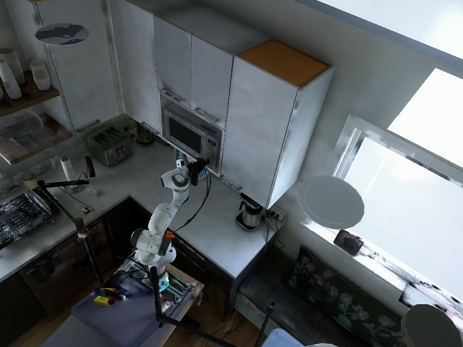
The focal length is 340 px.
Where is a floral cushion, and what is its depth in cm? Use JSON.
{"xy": [356, 310], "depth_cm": 253.1}
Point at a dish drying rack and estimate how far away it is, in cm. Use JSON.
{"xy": [15, 215], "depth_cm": 236.2}
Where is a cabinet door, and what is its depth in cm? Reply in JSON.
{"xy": [253, 151], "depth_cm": 199.3}
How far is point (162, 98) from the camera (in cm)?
228.4
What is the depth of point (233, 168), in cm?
219.8
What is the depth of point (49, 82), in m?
2.14
